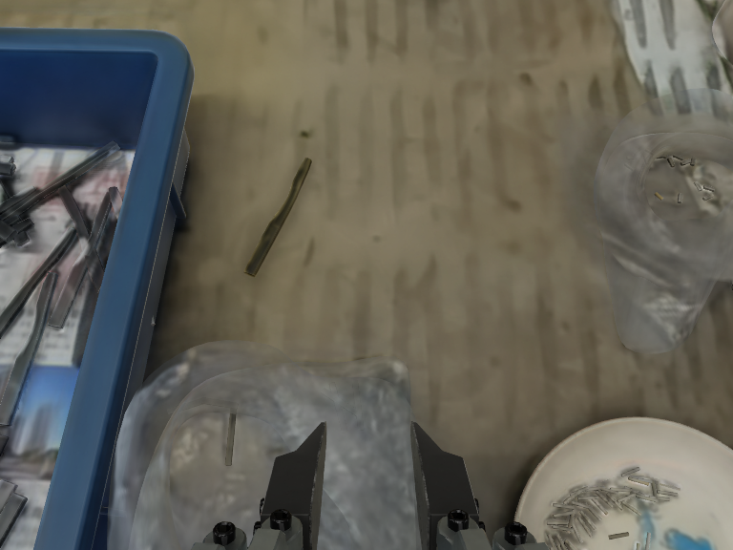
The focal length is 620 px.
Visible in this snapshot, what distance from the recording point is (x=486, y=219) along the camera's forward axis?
0.344m

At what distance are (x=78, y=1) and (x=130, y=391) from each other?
0.274 meters

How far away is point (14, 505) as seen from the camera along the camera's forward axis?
270 mm

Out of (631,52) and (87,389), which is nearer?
(87,389)

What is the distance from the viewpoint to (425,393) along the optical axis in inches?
12.03

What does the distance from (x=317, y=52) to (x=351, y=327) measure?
0.184m

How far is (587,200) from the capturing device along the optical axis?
0.349 metres

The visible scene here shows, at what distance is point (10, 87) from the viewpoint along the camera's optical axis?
317 mm

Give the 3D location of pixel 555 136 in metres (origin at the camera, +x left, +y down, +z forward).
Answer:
(-0.112, -0.082, 0.366)

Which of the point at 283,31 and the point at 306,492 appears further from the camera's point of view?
the point at 283,31

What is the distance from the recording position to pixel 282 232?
0.340 m

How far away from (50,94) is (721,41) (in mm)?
392

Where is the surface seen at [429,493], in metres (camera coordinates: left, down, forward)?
(-0.016, 0.057, 0.162)

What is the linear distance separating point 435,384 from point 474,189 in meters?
0.115

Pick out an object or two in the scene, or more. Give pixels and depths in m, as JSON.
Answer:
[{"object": "thin dark strip", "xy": [281, 218], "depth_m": 0.339}, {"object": "white plate", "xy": [658, 451], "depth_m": 0.284}, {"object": "clear plastic bag", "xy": [666, 250], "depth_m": 0.300}]

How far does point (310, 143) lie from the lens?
0.364 metres

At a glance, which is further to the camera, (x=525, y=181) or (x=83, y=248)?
(x=525, y=181)

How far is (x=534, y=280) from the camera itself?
32.9cm
